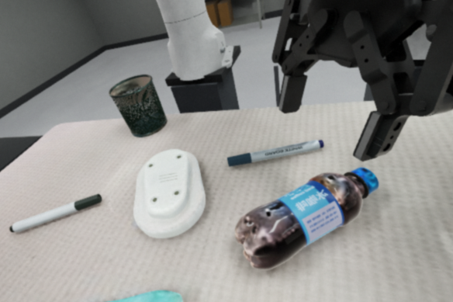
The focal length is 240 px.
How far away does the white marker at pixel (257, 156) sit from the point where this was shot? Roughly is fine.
35 cm

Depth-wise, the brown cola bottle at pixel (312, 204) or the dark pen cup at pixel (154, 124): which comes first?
the brown cola bottle

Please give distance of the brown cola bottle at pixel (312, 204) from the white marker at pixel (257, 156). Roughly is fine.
13 cm

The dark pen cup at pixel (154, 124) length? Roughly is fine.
13 cm

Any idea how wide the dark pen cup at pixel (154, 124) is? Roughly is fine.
8 cm

